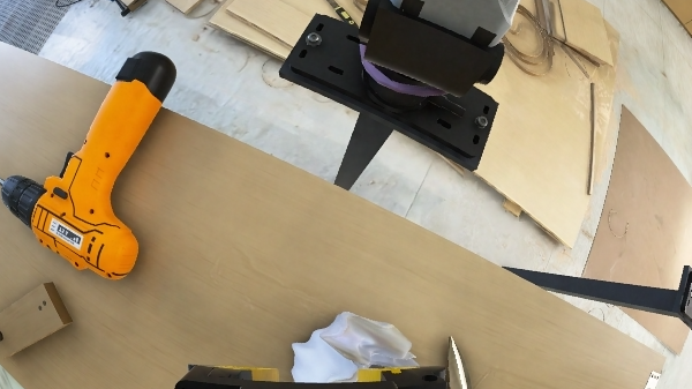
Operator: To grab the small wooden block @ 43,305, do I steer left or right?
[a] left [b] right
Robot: [a] left
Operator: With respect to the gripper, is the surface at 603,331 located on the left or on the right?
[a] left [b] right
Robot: [b] right
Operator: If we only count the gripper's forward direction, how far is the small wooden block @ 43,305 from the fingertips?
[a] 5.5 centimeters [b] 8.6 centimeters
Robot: [b] 8.6 centimeters
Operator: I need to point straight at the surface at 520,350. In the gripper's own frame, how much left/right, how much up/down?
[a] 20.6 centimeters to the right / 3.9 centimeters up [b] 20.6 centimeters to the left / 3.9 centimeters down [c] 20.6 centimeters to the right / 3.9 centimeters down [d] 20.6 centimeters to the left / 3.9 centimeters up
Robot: [c] 20.6 centimeters to the right / 3.9 centimeters down
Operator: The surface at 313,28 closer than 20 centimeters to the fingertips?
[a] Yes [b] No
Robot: [b] No
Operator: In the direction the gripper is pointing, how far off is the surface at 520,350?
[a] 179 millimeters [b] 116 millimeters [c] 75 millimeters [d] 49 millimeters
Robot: [b] 116 millimeters
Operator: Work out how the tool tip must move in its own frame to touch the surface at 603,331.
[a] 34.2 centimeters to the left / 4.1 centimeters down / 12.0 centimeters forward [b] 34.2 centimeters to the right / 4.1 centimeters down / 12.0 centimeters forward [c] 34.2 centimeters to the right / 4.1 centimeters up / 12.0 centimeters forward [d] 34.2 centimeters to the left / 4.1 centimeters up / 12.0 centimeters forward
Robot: [b] 34.2 centimeters to the right / 4.1 centimeters down / 12.0 centimeters forward
